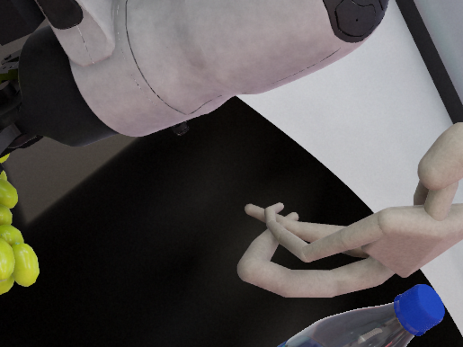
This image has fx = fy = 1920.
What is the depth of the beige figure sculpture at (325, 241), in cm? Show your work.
Real span ≈ 19.2 cm
Opposite edges: (238, 275), (456, 190)
Apparent span = sqrt((456 - 238)^2 + (275 - 190)^2) = 234 px
Distance from the camera = focal length * real span / apparent span = 1920 * 19.2 / 234 = 157.5 cm
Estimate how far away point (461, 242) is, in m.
2.715
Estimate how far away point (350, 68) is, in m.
2.742
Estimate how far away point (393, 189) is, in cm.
265.2
